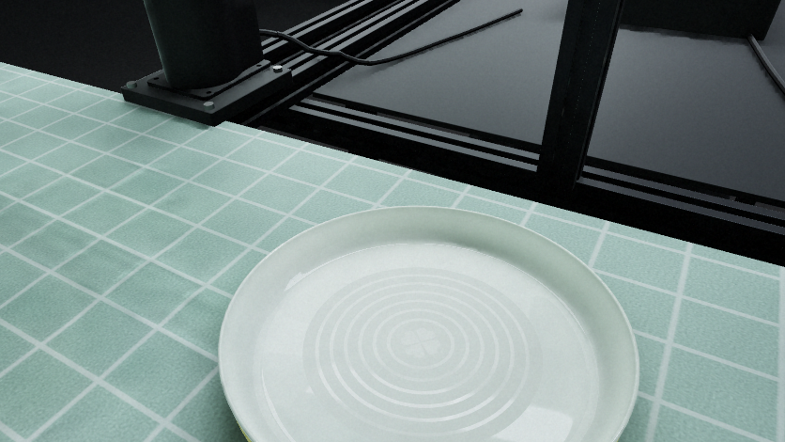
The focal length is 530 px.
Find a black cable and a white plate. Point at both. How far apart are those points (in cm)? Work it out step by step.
Black cable: at (299, 45), depth ≈ 57.0 cm
White plate: at (519, 348), depth ≈ 24.9 cm
Offset in the image plane ≈ 30.4 cm
Depth offset = 57.0 - 24.9 = 32.1 cm
Straight-line distance = √(offset in the image plane² + depth offset²) = √(30.4² + 32.1²) = 44.2 cm
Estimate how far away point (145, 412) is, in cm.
24.6
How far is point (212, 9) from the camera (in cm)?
45.7
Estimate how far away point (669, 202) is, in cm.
40.4
